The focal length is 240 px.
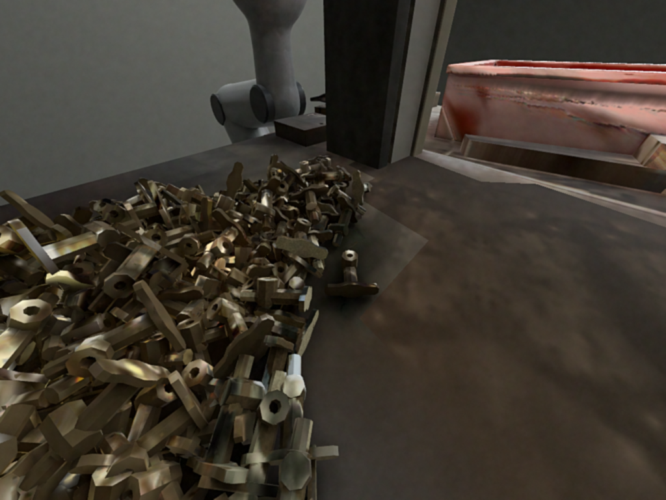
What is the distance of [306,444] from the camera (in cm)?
10.5

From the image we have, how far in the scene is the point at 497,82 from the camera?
0.429 meters

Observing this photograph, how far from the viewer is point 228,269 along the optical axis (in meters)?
0.194

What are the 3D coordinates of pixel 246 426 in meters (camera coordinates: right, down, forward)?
(-0.041, 0.083, 0.113)

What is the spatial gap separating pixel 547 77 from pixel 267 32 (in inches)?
25.06

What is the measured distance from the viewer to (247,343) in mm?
133

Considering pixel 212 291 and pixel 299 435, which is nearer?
pixel 299 435

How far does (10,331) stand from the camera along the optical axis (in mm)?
120

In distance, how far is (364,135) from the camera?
393 millimetres

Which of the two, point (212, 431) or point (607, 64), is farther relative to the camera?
point (607, 64)

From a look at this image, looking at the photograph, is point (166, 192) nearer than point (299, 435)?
No

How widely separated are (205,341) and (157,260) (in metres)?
0.064

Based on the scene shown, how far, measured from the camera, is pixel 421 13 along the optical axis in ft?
1.018

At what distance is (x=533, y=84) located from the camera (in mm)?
402

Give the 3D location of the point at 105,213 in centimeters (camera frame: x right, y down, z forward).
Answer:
(-16.7, -2.7, 17.6)

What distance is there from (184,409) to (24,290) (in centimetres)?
13.2

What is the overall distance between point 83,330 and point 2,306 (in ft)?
0.138
